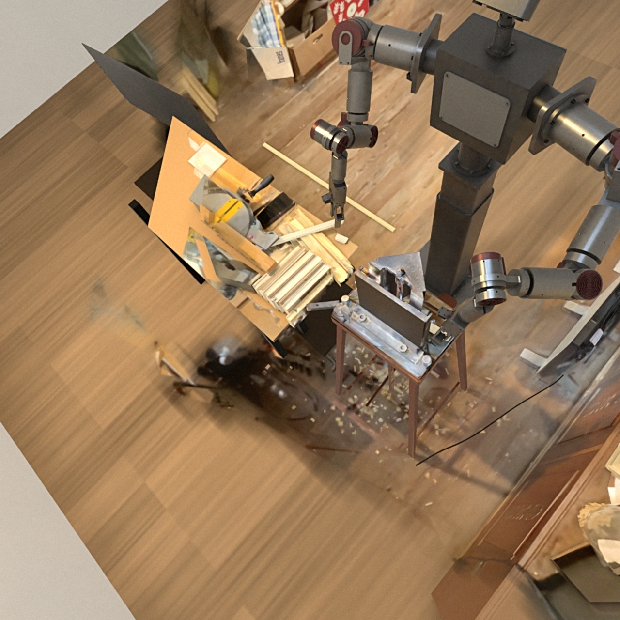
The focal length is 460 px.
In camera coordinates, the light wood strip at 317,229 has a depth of 1.70 meters.
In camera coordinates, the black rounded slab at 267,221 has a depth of 1.79 meters.
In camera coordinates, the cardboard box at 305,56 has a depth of 3.08 meters.
